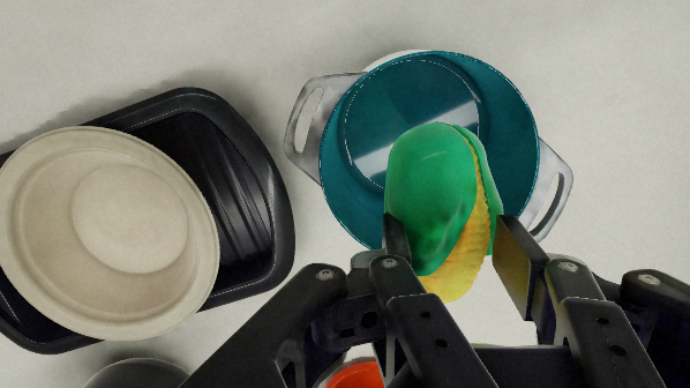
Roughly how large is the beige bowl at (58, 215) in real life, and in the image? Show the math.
True size ≈ 15.7 cm
Edge pixels: (18, 147), (189, 318)
Size in pixels = √((189 - 18)² + (318 - 147)²) = 242 px
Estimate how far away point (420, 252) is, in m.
0.15
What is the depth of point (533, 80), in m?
0.28
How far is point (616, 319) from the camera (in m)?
0.09
